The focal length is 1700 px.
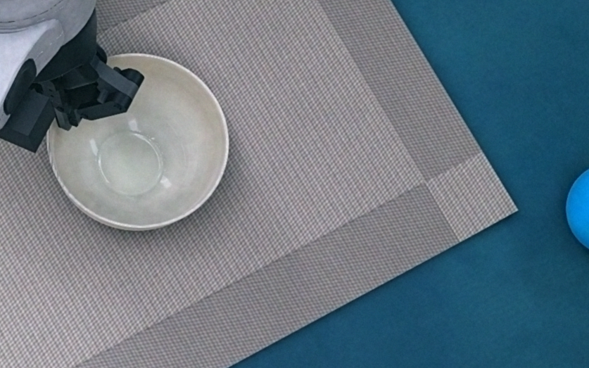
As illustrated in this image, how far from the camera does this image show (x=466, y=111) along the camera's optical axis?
1212mm

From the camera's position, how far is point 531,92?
1.224 m

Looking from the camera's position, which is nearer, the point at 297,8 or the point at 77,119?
the point at 77,119

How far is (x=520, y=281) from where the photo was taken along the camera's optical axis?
46.52 inches

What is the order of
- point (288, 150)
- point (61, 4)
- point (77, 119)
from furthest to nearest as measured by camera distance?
point (288, 150) → point (77, 119) → point (61, 4)

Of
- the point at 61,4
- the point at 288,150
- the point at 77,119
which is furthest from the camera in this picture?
the point at 288,150

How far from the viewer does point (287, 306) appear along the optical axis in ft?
3.763

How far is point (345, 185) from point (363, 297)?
0.080m

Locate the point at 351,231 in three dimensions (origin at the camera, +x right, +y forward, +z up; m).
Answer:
(0.039, 1.170, -0.033)

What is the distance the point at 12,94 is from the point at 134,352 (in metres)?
0.270

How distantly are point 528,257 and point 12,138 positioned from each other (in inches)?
16.27

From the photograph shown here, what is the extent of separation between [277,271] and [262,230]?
3.0cm

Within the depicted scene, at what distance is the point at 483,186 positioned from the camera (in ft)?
3.910

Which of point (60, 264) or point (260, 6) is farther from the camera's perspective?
point (260, 6)

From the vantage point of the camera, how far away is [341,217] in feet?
3.843

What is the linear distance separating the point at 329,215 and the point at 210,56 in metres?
0.140

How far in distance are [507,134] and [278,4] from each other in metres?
0.188

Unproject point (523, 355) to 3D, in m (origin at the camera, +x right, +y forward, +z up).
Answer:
(0.157, 1.167, -0.118)

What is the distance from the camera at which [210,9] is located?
47.28 inches

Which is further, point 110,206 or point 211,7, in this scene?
point 211,7

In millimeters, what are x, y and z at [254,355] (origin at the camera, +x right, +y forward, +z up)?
(-27, 1137, -115)

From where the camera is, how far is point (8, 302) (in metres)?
1.118

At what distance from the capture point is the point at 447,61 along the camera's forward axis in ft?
4.006
